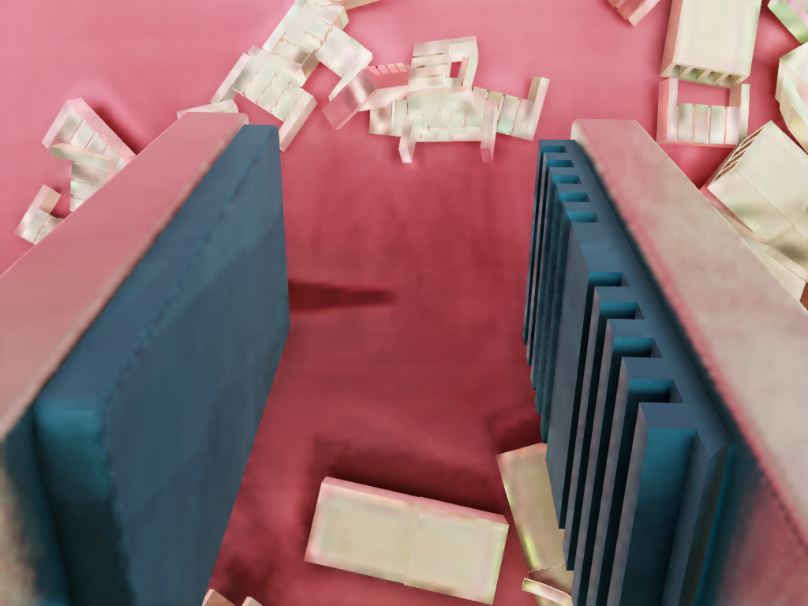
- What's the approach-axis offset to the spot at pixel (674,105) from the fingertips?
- 3.4cm
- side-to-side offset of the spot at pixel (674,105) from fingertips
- 3.3cm right
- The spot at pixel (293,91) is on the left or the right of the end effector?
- Left
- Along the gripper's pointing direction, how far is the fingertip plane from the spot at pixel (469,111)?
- 3.0cm
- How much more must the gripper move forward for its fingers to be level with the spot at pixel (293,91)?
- 3.4cm
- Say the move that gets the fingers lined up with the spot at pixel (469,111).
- 0.7cm right; 0.4cm up
